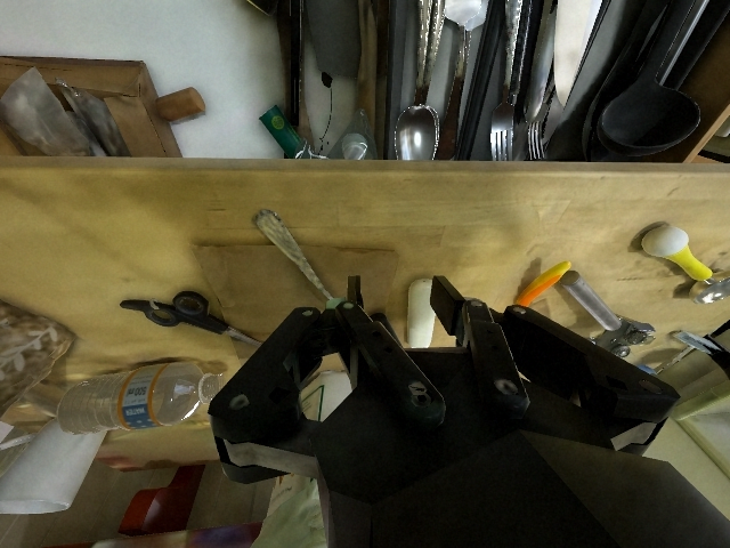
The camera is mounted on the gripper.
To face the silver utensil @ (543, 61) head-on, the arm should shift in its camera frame up.
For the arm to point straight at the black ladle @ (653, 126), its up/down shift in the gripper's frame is 11.9 cm up.
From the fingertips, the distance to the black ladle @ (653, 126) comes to 39.2 cm.
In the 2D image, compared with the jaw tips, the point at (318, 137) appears higher.
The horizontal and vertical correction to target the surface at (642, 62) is 30.5 cm right and 18.2 cm up.
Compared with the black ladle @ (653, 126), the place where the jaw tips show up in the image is lower.
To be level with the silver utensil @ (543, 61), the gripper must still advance 19.4 cm.
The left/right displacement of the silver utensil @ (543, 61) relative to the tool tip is 19.9 cm right.
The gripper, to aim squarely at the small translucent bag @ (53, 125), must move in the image up.
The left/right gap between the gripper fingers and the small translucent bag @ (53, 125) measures 31.3 cm left.
